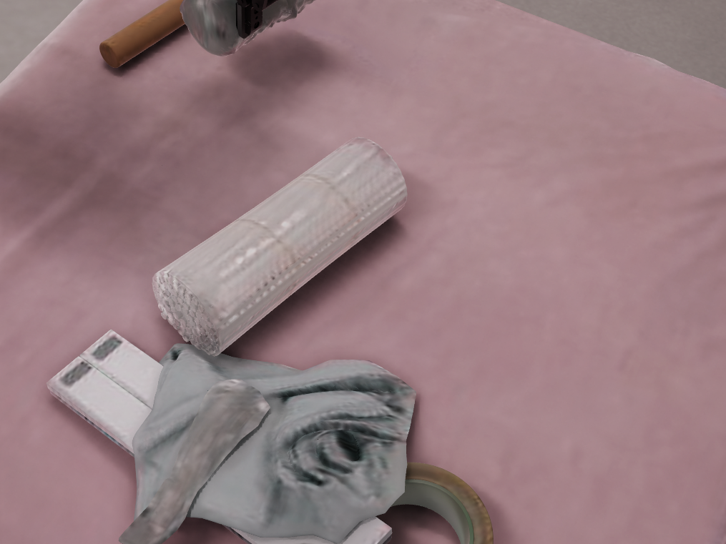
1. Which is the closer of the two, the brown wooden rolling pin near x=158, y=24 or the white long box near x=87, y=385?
the white long box
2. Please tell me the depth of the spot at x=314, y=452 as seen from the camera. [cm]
85.7 centimeters
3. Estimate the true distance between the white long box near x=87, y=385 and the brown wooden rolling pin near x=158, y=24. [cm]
39.2 centimeters
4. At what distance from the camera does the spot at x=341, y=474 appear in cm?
84.8 centimeters
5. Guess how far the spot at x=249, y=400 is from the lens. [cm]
89.5 centimeters
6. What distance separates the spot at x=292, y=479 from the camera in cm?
84.2 centimeters
